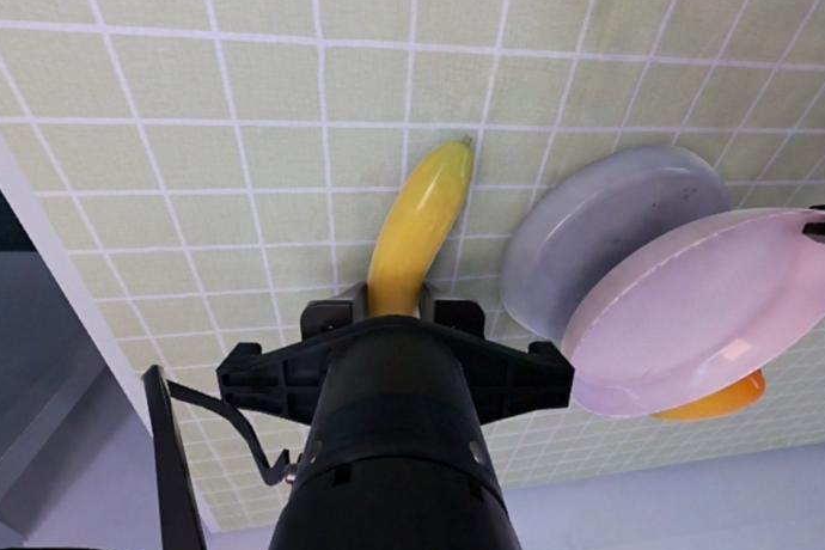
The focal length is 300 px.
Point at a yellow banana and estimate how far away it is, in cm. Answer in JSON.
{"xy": [393, 270], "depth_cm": 17.4}
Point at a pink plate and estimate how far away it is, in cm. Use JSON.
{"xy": [677, 297], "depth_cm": 20.4}
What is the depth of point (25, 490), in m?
0.45
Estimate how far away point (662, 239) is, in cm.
16.9
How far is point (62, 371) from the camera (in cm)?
52.2
